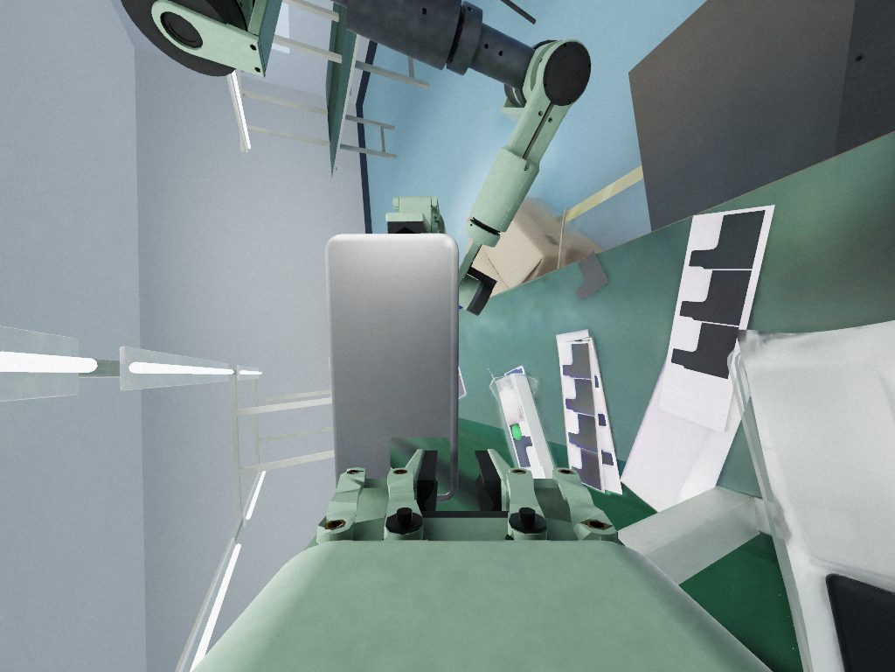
Input: Compute the depth of the blank white paper strip at column 658, row 442 in camera coordinates. [centimeters] Digits only.
Output: 47.8
Input: what in-plane offset gets the end effector aligned with the point at column 886, row 539 in the wrist cam view
[centimeters] Digits only. Positive means right and up.
Output: [36.2, -8.4]
Input: How far does the hand have to reach forward to get level with the point at column 889, row 507 (centimeters)? Digits only.
Output: 8.3
Input: How far do the arm's fingertips sit from the point at column 666, row 408 (centimeters)? Digits only.
Output: 41.7
Input: What forward distance along the gripper's pointing direction separates the fingertips from the point at column 886, row 539 (centimeters)? Digits only.
Output: 8.7
Input: Should the hand be moved left or right to match up with the blank white paper strip at column 658, row 442?
Output: right
